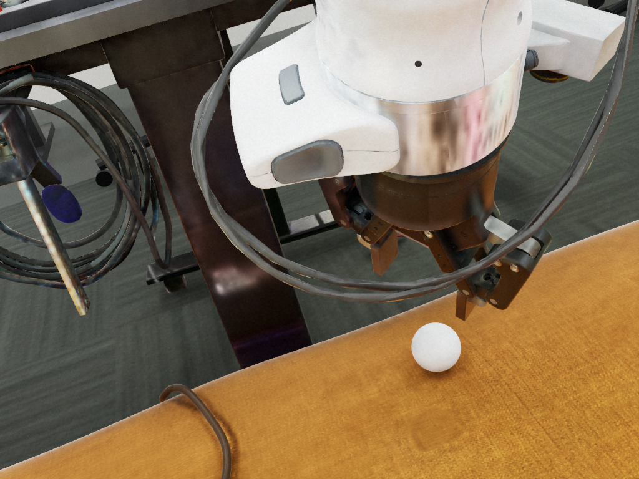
From the camera, how far is the small white ball located at (442,348) in centimeters? No need to be exact. Digits only.
51

Which is farther from the spot the photo was taken from, the black cable located at (180,387) or point (482,476)?
black cable located at (180,387)

What's the depth of point (147,120) in this frame in centimeters? No need to be exact. Digits only.
59

Which is the closer of the two, point (195,7) or point (59,62)?
point (195,7)

How much is the distance from the black cable located at (180,387) to the small white ball located at (442,348) in centimeters? No need to be exact. Digits only.
23

Check the photo: how much farther is point (211,221) than point (89,5) in centimeters? No need to be exact. Digits only.
13

